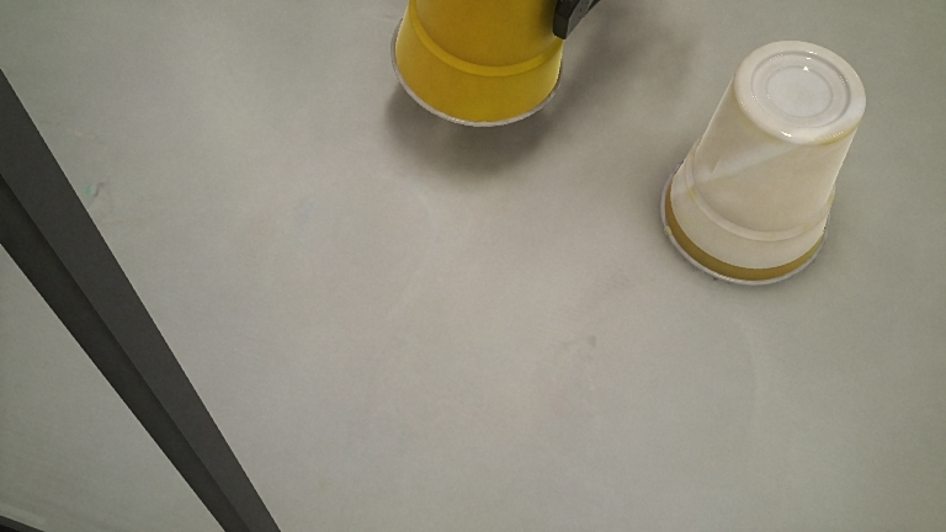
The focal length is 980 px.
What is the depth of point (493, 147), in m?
0.44
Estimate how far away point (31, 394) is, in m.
0.38
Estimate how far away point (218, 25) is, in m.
0.48
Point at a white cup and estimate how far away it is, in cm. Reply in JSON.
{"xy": [784, 147], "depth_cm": 34.9}
